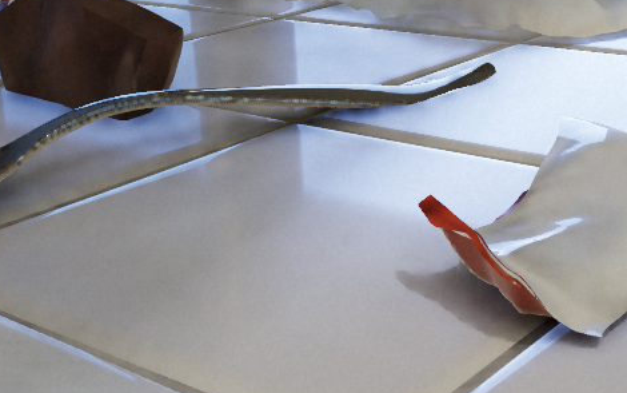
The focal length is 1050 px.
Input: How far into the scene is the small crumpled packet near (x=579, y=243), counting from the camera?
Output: ~0.165 m
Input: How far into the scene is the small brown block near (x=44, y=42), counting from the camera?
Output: ~0.298 m
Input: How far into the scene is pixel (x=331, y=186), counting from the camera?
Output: ~0.224 m
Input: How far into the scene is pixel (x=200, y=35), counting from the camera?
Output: ~0.400 m
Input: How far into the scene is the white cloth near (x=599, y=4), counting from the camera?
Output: ~0.367 m
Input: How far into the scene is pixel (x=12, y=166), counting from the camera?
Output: ~0.225 m
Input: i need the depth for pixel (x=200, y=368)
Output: ~0.153 m
